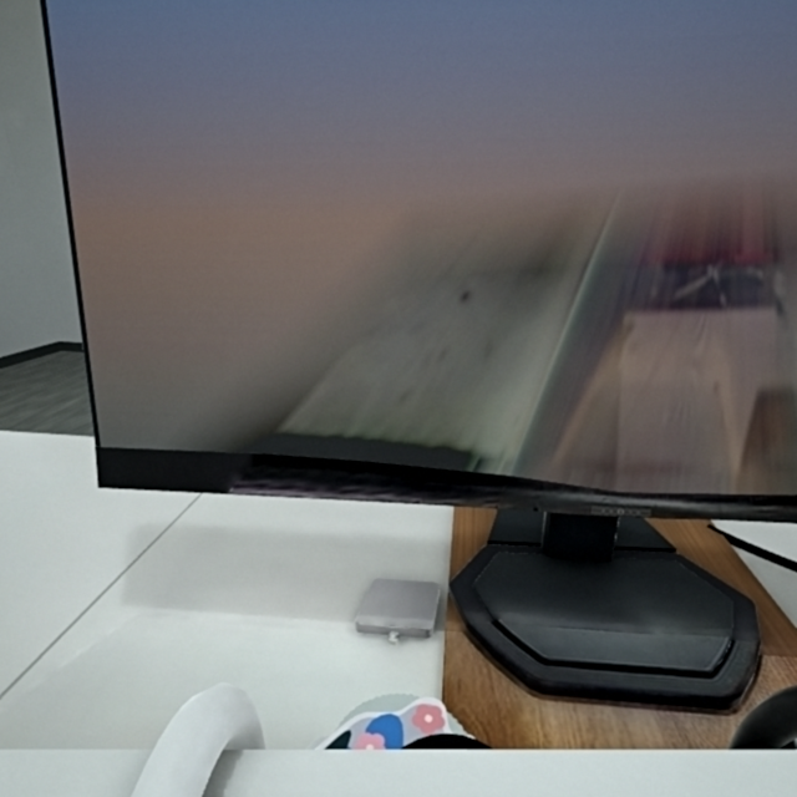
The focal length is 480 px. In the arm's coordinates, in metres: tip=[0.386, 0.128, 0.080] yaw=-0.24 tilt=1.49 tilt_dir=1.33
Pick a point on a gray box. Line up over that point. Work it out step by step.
Gray box: pixel (401, 605)
Spot straight below the gripper: (390, 759)
Gap right in the image ≈ 0.003 m
Gap up in the image ≈ 0.209 m
Image right, in the arm's axes = (cos(yaw), sin(yaw)) = (cos(-0.24), sin(-0.24)) = (0.971, -0.238)
Image up, in the arm's axes = (-sin(yaw), cos(yaw)) = (0.238, 0.971)
Move = gap right × image right + gap up × image up = 0.003 × (0.971, -0.238) + 0.209 × (0.238, 0.971) = (0.053, 0.202) m
New position = tip + move = (0.386, 0.128) + (0.053, 0.202) = (0.439, 0.330) m
Distance to move = √(0.053² + 0.202²) = 0.209 m
Lined up before the move (within 0.02 m)? 0.209 ≥ 0.02, so no
